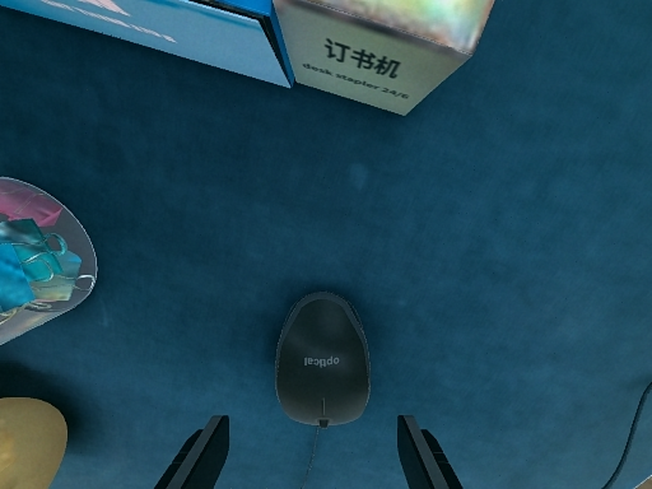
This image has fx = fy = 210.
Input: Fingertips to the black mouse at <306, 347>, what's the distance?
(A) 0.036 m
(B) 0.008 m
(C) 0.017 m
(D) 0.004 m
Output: (A)
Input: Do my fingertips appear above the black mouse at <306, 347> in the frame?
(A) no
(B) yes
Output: (A)
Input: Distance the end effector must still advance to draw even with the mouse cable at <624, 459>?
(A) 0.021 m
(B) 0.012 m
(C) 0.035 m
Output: (C)
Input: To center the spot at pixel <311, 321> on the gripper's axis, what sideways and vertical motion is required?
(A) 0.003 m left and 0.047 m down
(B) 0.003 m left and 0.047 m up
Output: (B)
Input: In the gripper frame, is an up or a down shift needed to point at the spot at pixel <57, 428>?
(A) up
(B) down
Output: (B)
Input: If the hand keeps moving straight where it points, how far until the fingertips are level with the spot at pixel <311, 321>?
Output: 0.018 m
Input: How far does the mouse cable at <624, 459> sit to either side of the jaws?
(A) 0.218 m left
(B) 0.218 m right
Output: (B)
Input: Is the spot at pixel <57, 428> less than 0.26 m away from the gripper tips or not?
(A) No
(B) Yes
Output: (B)
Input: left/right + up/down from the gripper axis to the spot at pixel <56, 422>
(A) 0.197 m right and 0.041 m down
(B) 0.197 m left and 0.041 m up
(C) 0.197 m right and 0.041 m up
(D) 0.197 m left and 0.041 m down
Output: (D)
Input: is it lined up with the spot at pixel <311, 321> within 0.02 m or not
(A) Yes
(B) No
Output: (B)
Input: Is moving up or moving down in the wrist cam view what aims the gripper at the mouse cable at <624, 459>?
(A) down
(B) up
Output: (A)
